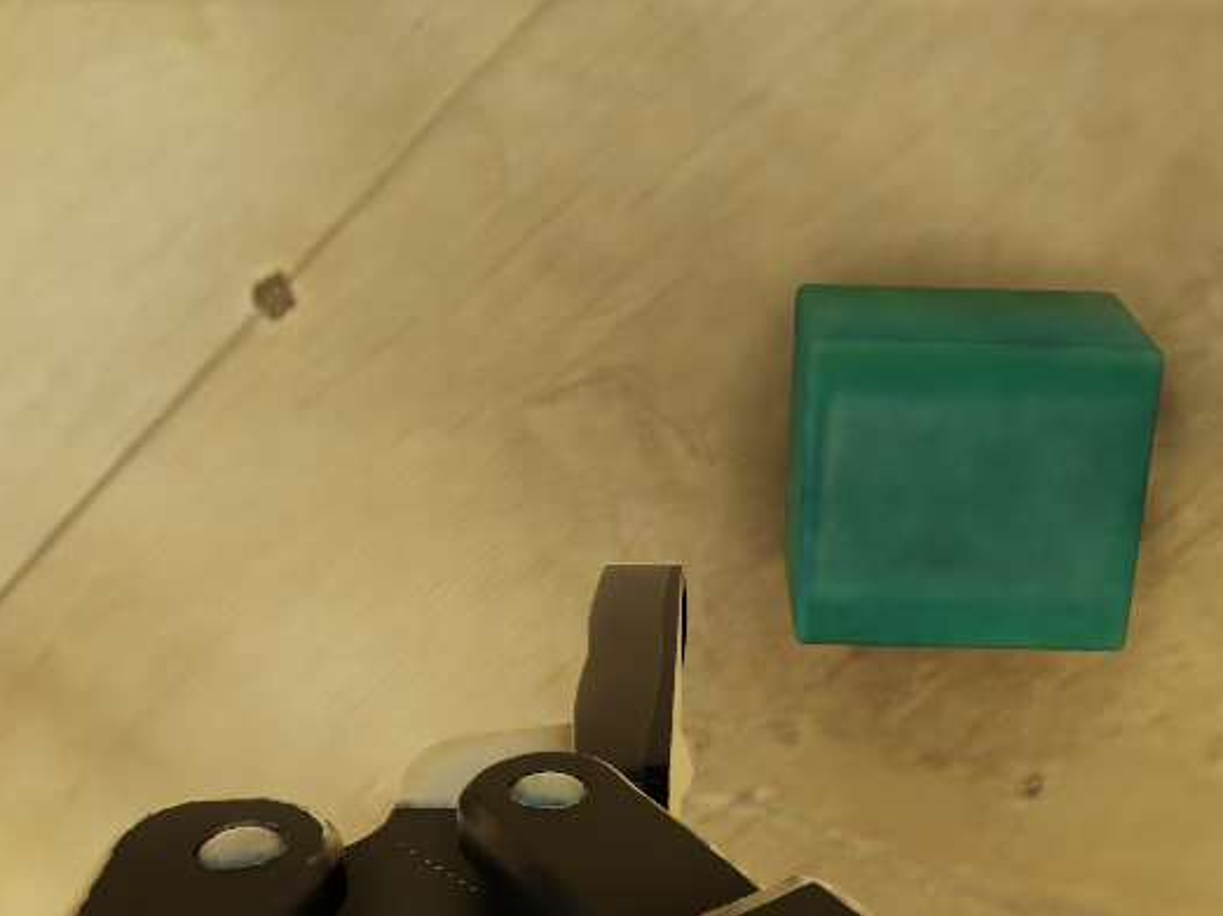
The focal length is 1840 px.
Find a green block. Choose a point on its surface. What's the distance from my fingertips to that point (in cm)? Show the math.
Where the fingertips would meet: at (1058, 624), depth ≈ 16.9 cm
Green block: at (1041, 434), depth ≈ 20.6 cm
Ahead = object depth - fingertip depth = 20.6 - 16.9 = 3.7 cm
Right of the fingertips ≈ 0.5 cm
Down from the fingertips ≈ -2.2 cm
Straight-line distance = √(ahead² + right² + down²) = √(3.7² + 0.5² + (-2.2)²) = 4.3 cm
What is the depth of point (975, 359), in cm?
20.2
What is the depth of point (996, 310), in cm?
21.5
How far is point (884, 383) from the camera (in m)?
0.203
